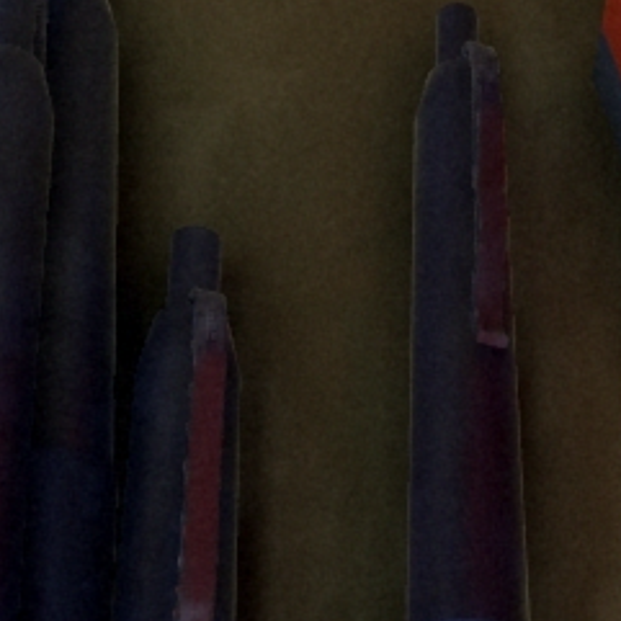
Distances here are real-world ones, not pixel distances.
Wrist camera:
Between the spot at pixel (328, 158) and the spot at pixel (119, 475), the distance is 51 mm.
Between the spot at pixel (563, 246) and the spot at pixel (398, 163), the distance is 25 mm.
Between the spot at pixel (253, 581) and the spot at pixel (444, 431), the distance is 25 mm.
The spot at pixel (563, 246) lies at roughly 128 mm from the camera.
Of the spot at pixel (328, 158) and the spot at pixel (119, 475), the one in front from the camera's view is the spot at pixel (119, 475).
